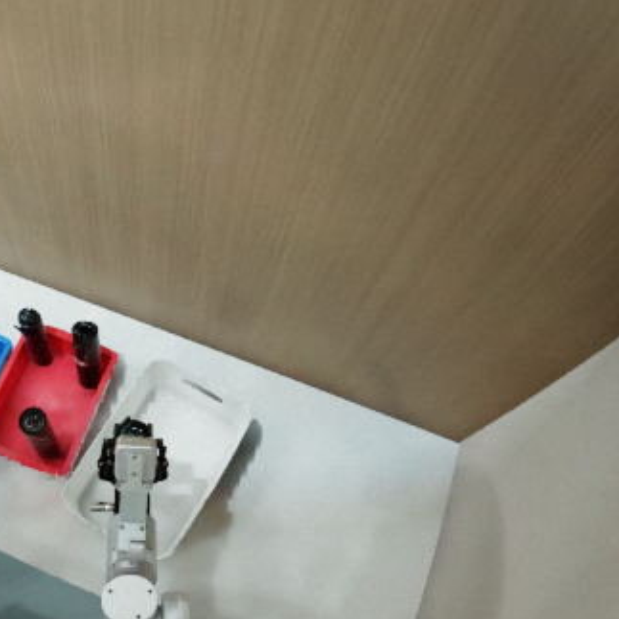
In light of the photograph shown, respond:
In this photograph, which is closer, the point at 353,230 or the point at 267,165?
the point at 267,165

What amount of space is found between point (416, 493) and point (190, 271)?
1.941ft

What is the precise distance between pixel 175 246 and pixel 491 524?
0.66 meters

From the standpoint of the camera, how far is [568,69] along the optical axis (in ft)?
1.55

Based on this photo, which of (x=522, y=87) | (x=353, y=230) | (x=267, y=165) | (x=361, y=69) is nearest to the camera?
(x=522, y=87)

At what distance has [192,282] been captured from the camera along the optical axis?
942mm

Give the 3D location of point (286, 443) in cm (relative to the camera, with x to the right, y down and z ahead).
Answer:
(-3.8, 24.4, 106.5)

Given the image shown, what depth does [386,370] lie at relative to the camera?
3.305ft

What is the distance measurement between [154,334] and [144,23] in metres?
0.67

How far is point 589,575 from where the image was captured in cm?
60.0

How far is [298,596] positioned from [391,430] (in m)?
0.36

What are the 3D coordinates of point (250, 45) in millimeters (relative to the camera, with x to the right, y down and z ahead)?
(-47, -259, 542)

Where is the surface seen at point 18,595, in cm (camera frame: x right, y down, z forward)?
(-75.6, 78.0, 132.4)

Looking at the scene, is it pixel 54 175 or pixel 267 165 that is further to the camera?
pixel 54 175

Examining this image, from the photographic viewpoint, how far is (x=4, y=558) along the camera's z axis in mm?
1359

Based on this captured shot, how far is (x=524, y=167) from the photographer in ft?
1.91

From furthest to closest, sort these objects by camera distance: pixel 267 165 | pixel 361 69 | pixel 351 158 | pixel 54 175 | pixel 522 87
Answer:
pixel 54 175, pixel 267 165, pixel 351 158, pixel 361 69, pixel 522 87

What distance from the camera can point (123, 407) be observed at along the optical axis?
0.92 meters

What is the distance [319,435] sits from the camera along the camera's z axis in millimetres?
1088

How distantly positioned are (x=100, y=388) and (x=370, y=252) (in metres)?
0.51

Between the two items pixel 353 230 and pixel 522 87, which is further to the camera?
pixel 353 230

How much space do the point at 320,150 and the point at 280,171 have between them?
6.5 cm

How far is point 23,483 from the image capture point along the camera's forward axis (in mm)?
902
